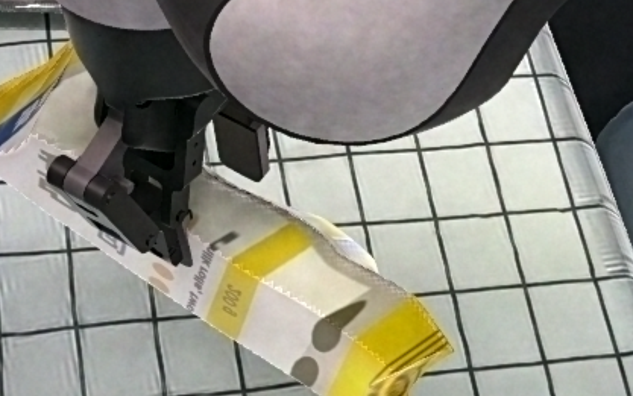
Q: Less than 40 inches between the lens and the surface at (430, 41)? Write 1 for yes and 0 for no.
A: 1
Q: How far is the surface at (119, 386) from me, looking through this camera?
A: 34.8 inches
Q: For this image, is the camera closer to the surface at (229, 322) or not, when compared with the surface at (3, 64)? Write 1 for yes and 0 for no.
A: 1
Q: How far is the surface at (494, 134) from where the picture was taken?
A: 39.0 inches
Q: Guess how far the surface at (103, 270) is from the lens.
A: 36.4 inches
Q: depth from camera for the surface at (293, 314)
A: 29.7 inches
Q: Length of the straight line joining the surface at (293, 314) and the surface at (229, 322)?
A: 2.0 inches
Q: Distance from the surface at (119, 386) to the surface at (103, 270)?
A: 2.7 inches
